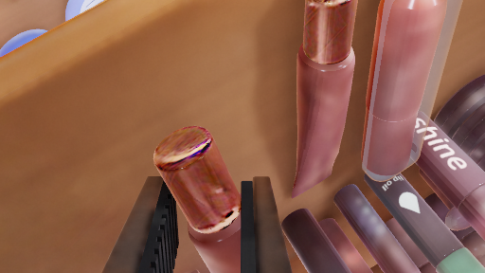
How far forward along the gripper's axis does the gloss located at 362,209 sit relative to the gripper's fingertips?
10.5 cm

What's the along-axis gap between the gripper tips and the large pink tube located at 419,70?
5.7 cm

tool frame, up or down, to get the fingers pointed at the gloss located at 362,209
Down

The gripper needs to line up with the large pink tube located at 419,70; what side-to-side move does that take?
Right by 7.1 cm

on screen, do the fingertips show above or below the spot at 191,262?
Above

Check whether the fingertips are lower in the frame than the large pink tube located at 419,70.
Yes

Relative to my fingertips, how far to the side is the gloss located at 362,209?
Right by 7.1 cm

